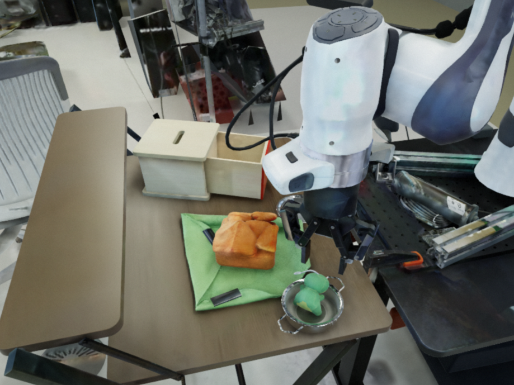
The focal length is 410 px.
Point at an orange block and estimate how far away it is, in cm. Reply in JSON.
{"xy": [247, 240], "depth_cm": 71.1}
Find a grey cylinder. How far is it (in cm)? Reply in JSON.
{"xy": [437, 203], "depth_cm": 80.0}
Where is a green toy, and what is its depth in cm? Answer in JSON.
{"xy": [316, 285], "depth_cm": 65.6}
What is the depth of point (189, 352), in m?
0.621
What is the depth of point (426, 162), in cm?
90.6
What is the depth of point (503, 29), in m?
0.391
